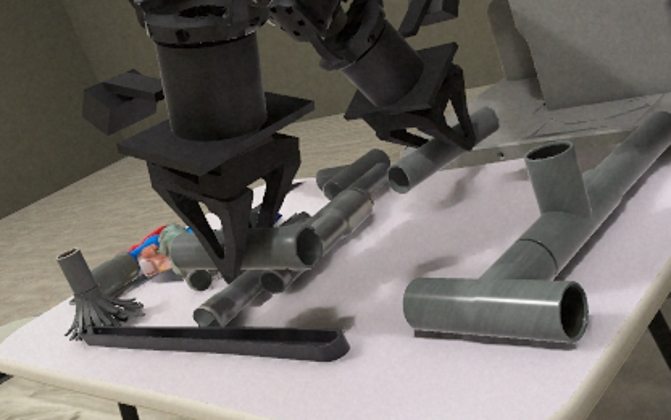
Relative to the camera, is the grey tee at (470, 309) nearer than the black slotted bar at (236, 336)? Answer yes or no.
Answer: Yes.
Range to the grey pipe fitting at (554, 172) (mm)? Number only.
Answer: 468
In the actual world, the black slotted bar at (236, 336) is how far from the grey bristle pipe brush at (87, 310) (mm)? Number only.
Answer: 181
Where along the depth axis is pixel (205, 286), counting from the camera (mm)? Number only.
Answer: 677
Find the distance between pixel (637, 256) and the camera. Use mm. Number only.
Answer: 457
